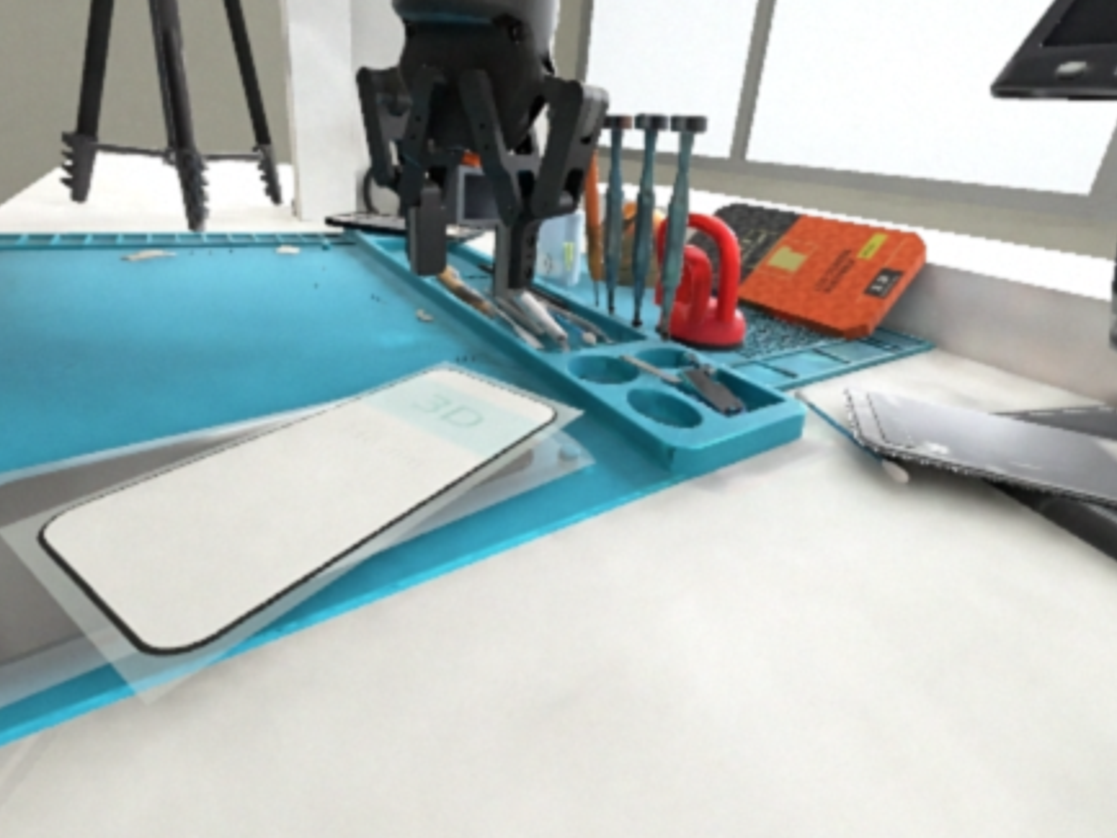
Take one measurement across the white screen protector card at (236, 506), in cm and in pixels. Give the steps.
Real size ~ 14.7 cm
Edges: (72, 617), (450, 363)
Size in the image = sqrt((450 - 72)**2 + (617 - 363)**2) = 455 px
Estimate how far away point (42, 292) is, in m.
0.320
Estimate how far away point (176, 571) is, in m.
0.127
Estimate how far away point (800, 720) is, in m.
0.122
